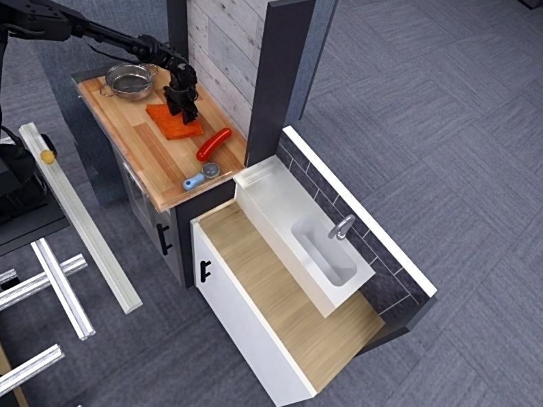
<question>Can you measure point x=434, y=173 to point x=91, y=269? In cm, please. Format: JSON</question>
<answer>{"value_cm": 152}</answer>
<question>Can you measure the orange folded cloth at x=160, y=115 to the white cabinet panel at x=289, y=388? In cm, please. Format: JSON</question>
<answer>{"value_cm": 71}</answer>
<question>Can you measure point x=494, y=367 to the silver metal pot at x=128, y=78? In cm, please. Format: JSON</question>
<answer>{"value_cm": 157}</answer>
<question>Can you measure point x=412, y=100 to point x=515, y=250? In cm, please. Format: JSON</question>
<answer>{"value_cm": 101}</answer>
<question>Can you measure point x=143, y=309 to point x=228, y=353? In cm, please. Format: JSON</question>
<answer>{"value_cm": 31}</answer>
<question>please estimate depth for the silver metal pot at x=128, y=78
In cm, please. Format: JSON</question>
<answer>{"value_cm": 93}</answer>
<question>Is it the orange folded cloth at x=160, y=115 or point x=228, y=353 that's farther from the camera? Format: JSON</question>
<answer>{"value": "point x=228, y=353"}</answer>
